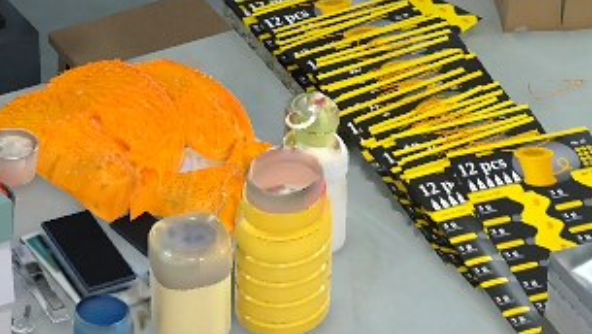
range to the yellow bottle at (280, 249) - 431 cm
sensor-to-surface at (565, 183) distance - 463 cm
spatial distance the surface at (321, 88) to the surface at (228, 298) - 51 cm
